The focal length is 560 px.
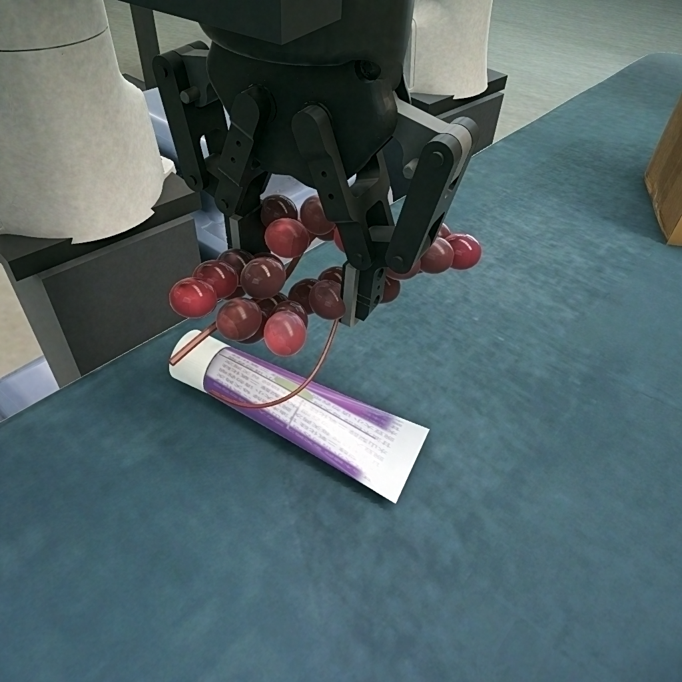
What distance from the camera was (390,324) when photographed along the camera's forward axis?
416mm

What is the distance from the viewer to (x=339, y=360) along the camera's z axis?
1.268 ft

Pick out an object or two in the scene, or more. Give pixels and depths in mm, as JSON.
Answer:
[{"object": "dark red grapes", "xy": [287, 228], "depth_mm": 253}]

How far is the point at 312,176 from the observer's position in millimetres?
216

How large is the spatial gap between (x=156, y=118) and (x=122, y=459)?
0.413m

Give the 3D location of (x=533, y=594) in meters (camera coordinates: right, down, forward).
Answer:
(0.095, 0.125, 0.276)

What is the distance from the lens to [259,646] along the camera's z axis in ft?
0.834

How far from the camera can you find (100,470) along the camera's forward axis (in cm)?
31.6

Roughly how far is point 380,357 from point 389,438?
8.1cm

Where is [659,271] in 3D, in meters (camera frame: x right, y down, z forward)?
(0.273, -0.060, 0.479)

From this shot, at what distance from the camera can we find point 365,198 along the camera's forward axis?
0.742 feet

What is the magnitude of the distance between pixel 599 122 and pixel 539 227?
28.9 cm

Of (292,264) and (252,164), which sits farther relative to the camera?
(292,264)

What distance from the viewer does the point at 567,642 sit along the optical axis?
261 mm

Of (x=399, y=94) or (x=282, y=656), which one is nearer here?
(x=399, y=94)

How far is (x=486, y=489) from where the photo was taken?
0.318 metres

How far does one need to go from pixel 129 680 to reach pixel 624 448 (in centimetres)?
29.5

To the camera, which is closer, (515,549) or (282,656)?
(282,656)
